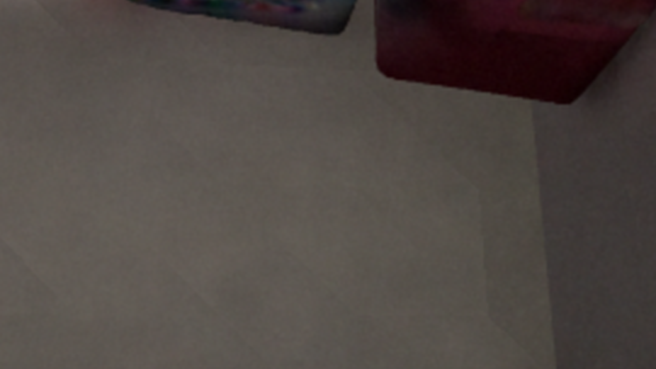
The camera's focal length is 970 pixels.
Camera distance of the surface at (518, 8)? -> 51.0cm
Estimate the real-world distance between the surface at (572, 76) and the surface at (477, 3). -> 8.2cm
Is the surface at (647, 10) or the surface at (164, 6) the nearer one? -> The surface at (647, 10)
So how far away from us is the surface at (477, 3) in this picture? -> 50.7cm
